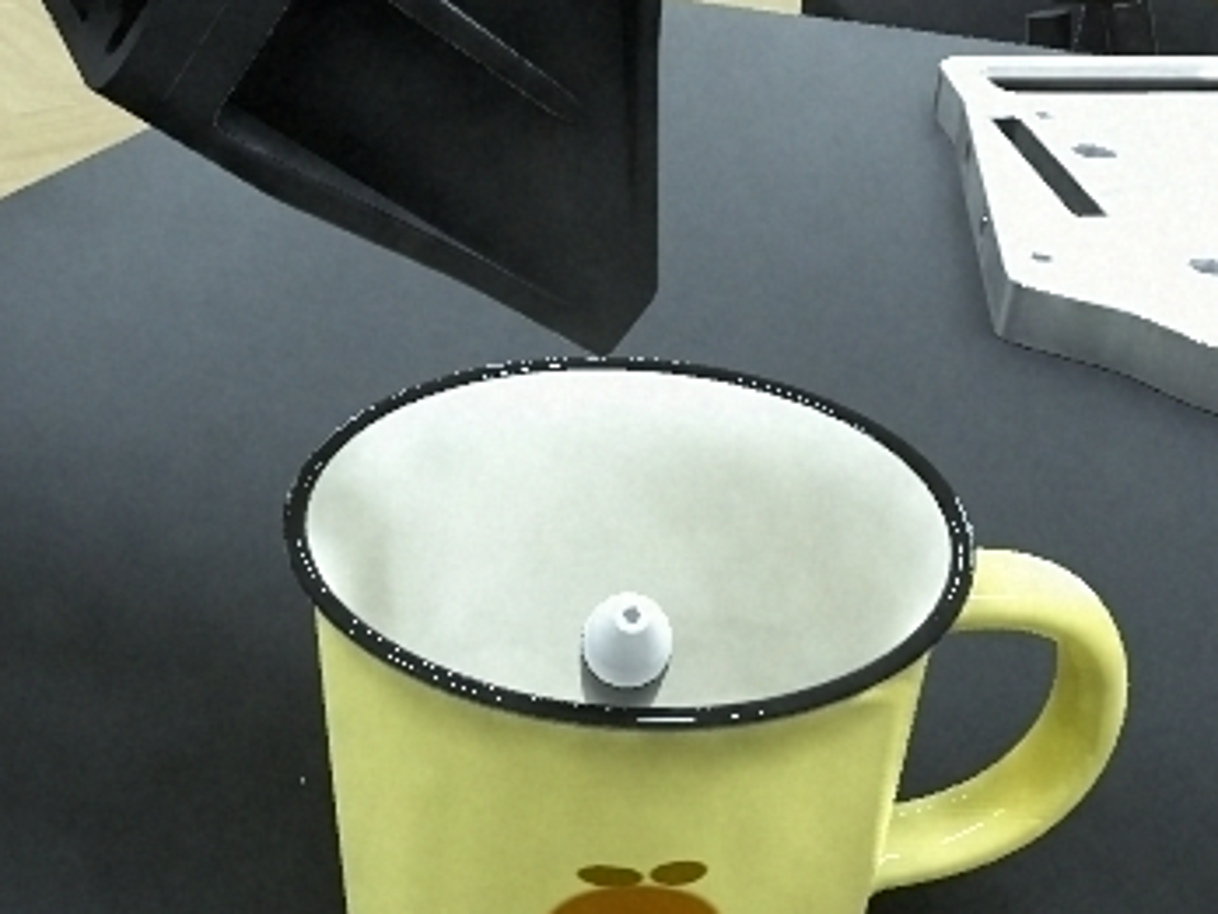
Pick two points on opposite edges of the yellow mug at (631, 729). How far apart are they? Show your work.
Actual size ≈ 11.7 cm
Edge pixels: (332, 781), (1123, 644)
Size in the image = sqrt((1123 - 332)^2 + (781 - 644)^2) = 803 px
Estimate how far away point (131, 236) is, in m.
0.53
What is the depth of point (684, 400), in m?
0.26
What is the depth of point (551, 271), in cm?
19.9
